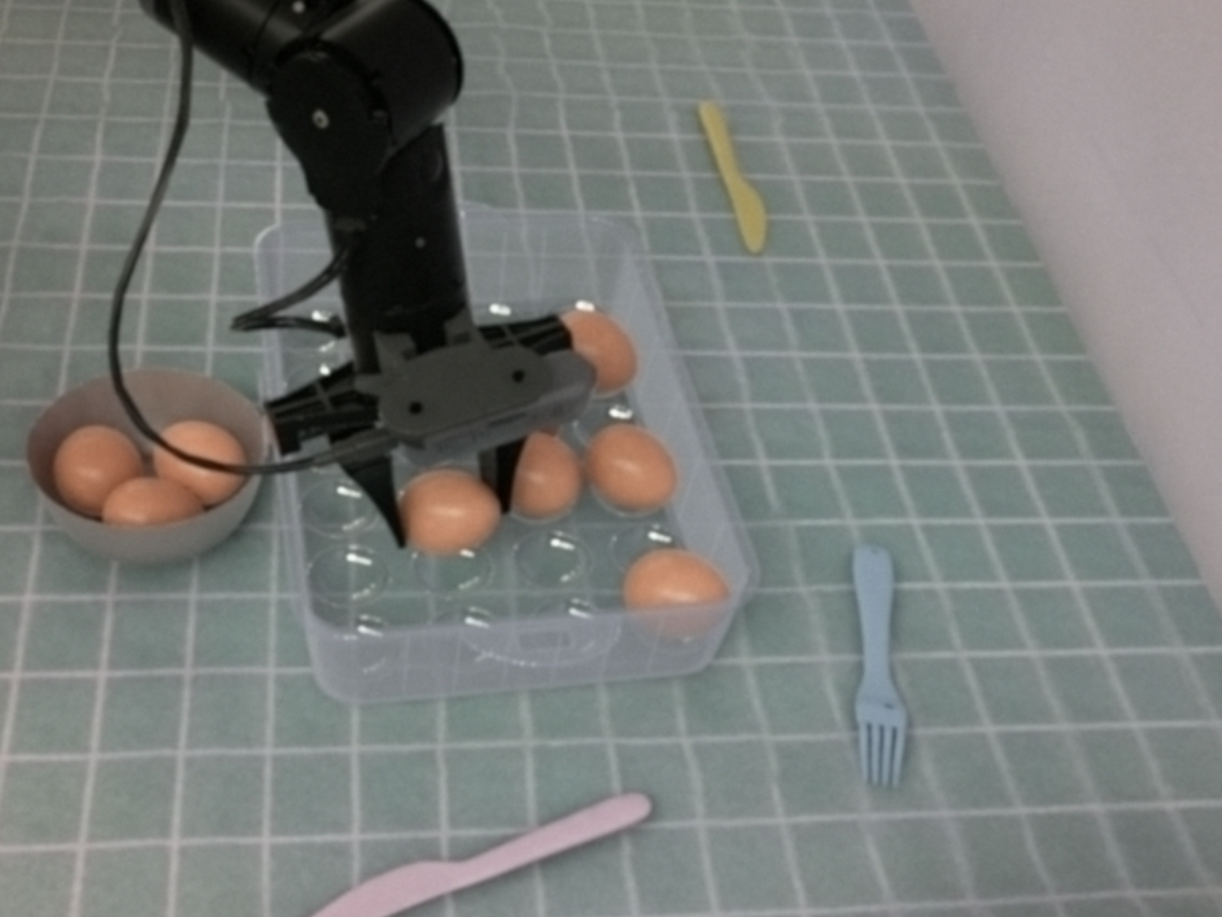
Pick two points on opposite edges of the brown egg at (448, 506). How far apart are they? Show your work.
Real size: about 4.1 cm
Opposite edges: (440, 470), (460, 551)
Apparent size = sqrt((460 - 440)^2 + (551 - 470)^2) = 83 px
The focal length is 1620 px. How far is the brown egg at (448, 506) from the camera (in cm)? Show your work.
Depth = focal length * real size / apparent size = 1620 * 4.1 / 83 = 80.0 cm
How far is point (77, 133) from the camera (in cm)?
107.0
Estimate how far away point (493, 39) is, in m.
1.214
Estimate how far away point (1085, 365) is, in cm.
101.6
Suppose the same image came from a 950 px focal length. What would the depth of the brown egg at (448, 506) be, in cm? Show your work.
Depth = focal length * real size / apparent size = 950 * 4.1 / 83 = 46.9 cm
